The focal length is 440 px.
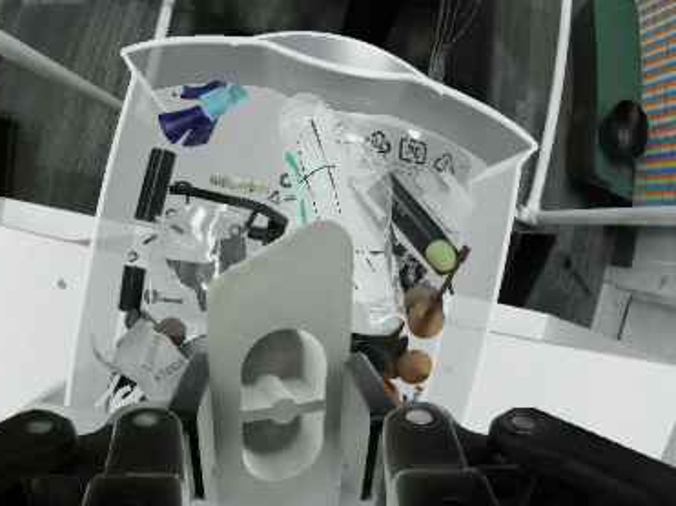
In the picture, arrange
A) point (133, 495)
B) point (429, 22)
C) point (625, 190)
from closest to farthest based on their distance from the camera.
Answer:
point (133, 495) < point (625, 190) < point (429, 22)

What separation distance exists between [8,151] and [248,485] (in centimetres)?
129.4

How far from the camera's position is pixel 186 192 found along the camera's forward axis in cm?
17.7

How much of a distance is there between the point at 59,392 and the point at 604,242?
1.407m

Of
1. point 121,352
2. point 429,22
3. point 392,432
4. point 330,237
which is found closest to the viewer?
point 392,432

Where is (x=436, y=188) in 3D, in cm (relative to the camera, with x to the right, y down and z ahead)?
(4.1, -2.7, 17.7)

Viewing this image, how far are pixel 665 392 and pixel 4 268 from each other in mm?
625

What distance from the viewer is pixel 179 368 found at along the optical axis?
0.156 metres

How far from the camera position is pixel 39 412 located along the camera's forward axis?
60mm

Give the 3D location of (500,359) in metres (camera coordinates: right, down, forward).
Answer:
(0.129, 0.082, 0.322)

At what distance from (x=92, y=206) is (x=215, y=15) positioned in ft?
2.026

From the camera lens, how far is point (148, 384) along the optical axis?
15.0cm

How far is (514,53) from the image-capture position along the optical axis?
44.04 inches

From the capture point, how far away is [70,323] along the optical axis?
0.282 metres

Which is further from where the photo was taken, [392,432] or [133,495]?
[392,432]

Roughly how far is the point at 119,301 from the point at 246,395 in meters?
0.097

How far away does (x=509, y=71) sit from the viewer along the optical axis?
112.0 centimetres

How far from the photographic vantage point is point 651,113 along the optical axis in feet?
3.141

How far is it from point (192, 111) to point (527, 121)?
1179 millimetres

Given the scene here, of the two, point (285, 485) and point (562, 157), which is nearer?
point (285, 485)

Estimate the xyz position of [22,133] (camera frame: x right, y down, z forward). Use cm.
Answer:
(-88.1, -35.2, 97.6)

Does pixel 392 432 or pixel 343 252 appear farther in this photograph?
pixel 343 252

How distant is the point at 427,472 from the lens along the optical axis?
0.049 meters
